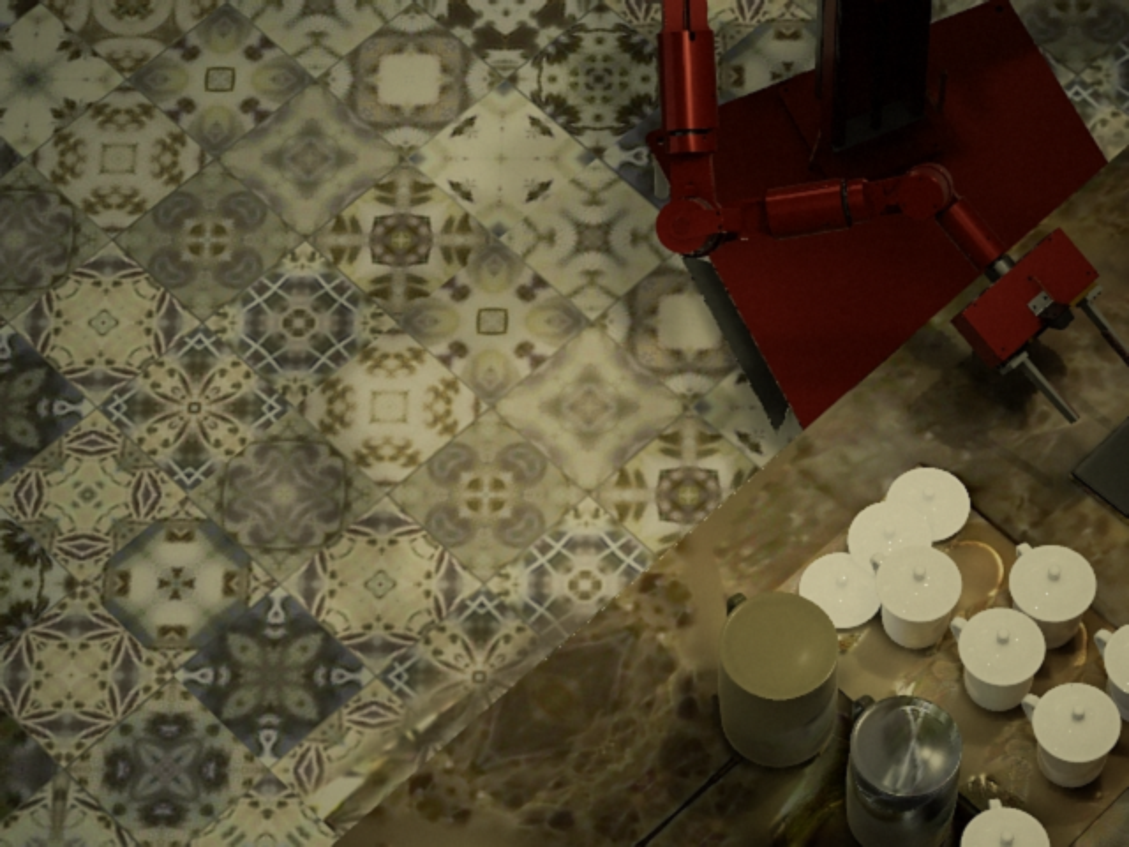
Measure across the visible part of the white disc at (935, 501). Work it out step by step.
Actual size ~ 9.2 cm
Edge pixels: (905, 474), (962, 525)
Size in pixels = sqrt((962 - 905)**2 + (525 - 474)**2) = 76 px
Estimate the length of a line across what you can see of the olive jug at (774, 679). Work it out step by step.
Actual size ~ 13.2 cm
Edge pixels: (718, 679), (837, 679)
Size in pixels = 837 - 718 = 119 px
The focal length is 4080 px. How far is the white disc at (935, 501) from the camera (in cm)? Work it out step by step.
Distance from the camera = focal length * actual size / size in pixels = 4080 * 9.2 / 76 = 493.9 cm
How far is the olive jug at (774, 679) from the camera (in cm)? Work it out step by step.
Distance from the camera = focal length * actual size / size in pixels = 4080 * 13.2 / 119 = 452.6 cm
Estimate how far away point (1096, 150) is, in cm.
564.1
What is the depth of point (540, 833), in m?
4.583
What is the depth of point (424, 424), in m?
5.775
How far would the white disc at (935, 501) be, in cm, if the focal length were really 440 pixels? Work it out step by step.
Distance from the camera = focal length * actual size / size in pixels = 440 * 9.2 / 76 = 53.3 cm
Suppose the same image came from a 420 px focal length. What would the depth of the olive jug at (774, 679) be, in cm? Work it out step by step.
Distance from the camera = focal length * actual size / size in pixels = 420 * 13.2 / 119 = 46.6 cm
